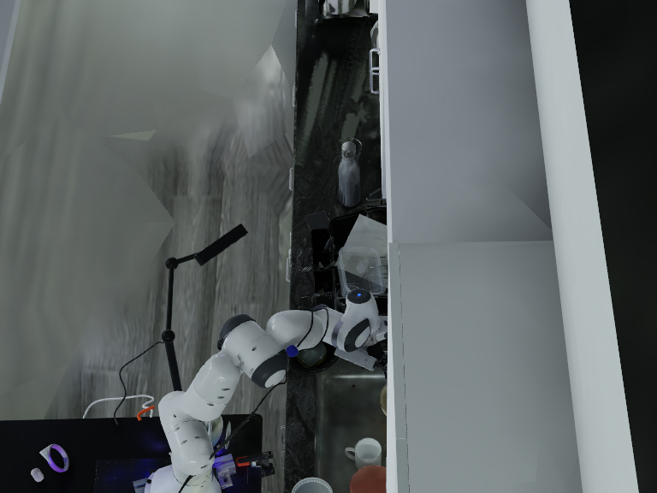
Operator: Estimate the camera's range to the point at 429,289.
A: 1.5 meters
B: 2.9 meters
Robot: B
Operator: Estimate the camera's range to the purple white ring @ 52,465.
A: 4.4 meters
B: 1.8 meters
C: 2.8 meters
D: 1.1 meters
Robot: A
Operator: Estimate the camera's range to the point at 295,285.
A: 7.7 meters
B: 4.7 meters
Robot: B
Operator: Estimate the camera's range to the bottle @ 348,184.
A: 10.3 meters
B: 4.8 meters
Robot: B
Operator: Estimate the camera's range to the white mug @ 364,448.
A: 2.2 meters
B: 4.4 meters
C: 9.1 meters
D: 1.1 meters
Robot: B
